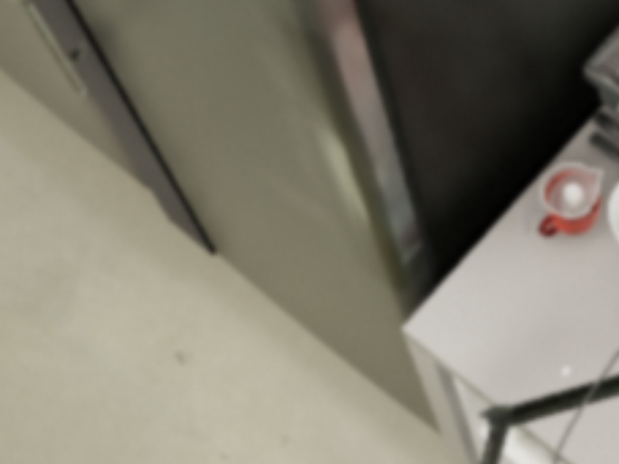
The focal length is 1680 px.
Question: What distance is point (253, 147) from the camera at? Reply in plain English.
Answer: Depth: 2.55 m.

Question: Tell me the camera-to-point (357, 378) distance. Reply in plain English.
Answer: Estimated at 3.51 m.

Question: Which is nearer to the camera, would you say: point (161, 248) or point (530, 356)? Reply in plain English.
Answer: Point (530, 356) is the nearer one.

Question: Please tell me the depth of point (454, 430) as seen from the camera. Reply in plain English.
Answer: I'd say 2.90 m.

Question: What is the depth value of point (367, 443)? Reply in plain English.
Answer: Maybe 3.44 m.

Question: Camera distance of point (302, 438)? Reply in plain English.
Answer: About 3.47 m.

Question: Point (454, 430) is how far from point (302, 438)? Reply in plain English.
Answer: Roughly 0.64 m.

